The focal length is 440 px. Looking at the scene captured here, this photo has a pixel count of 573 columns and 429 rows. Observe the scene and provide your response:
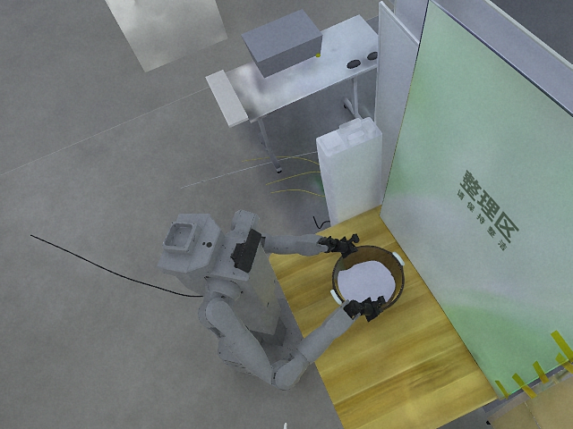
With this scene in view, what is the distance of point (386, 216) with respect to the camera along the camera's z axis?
2.586 metres

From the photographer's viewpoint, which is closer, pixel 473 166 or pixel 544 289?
pixel 544 289

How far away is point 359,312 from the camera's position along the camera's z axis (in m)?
2.051

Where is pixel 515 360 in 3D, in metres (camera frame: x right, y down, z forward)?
(0.962, 0.615, 1.865)

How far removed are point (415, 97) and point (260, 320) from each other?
4.305 feet

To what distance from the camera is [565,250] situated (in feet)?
4.560

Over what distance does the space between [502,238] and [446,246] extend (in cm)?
41.9

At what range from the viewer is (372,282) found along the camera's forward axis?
2359 mm

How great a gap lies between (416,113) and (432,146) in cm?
15.9

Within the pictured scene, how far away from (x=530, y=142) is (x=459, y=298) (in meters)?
0.988

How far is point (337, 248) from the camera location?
89.85 inches

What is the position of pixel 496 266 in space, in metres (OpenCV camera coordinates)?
(0.836, 0.209, 1.767)

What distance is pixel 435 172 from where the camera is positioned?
1929 millimetres

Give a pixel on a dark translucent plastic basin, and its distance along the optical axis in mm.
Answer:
(393, 258), 2323 mm

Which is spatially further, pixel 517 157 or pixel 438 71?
pixel 438 71

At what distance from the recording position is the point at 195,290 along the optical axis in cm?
211.2

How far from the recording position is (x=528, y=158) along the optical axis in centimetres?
139.6

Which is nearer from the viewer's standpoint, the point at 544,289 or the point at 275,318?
the point at 544,289
